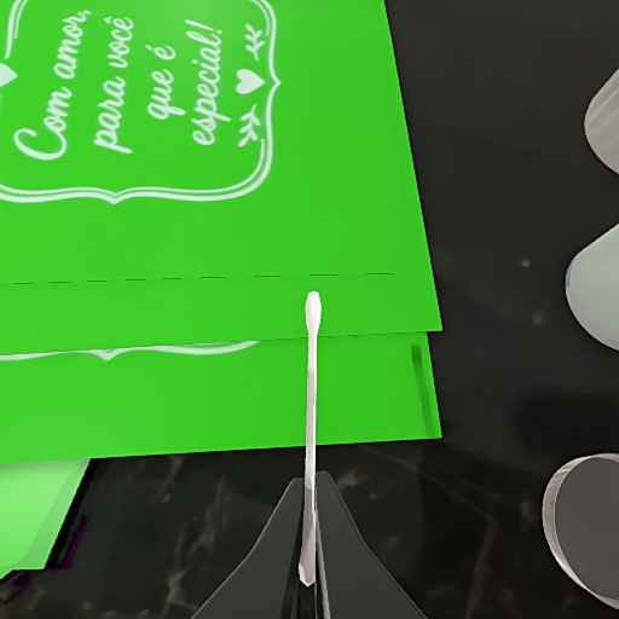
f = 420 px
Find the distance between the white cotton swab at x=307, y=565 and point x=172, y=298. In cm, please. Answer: About 17.9 cm.
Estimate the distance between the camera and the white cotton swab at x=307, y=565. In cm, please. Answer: About 9.2 cm.
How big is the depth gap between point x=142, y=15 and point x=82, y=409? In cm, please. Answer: About 8.6 cm.
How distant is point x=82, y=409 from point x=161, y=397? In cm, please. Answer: About 4.1 cm.
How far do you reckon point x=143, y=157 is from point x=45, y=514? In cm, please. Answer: About 20.9 cm.
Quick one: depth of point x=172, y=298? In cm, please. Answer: About 24.0 cm.
